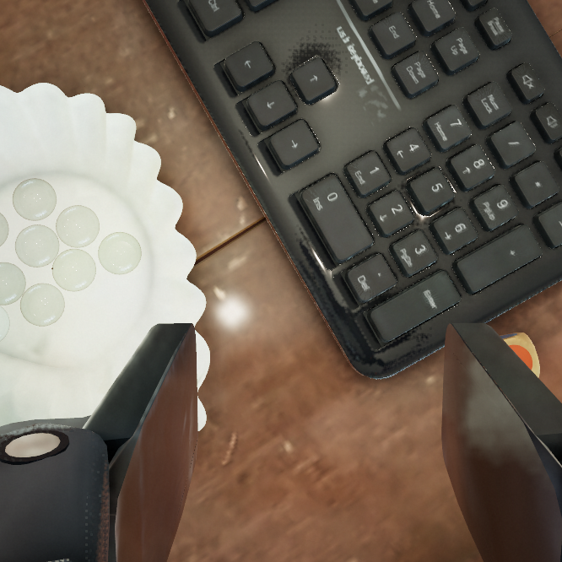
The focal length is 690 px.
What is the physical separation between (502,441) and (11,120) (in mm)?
248

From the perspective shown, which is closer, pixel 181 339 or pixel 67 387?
pixel 181 339

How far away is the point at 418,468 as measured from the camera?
0.296 meters

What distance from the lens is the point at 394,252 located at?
0.282 metres

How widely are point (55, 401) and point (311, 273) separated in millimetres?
114

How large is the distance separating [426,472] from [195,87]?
7.56 inches

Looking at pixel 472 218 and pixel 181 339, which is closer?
pixel 181 339

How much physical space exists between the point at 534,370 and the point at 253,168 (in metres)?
0.142

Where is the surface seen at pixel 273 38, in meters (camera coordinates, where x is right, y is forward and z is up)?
(-0.003, 0.291, 0.102)

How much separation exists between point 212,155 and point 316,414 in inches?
4.79

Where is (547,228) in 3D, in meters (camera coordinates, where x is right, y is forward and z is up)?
(0.108, 0.278, 0.021)

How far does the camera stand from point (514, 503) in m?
0.070

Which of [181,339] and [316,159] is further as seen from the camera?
[316,159]

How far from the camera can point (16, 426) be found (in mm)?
75

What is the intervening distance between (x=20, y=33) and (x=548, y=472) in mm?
309

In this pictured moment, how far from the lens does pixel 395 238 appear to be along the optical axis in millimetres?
285

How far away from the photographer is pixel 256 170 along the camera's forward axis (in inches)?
11.41

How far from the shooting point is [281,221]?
0.947ft

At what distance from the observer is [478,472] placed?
0.273 ft

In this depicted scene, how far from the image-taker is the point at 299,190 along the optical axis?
0.945ft

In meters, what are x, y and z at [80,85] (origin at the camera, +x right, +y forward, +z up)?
(-0.088, 0.305, 0.086)
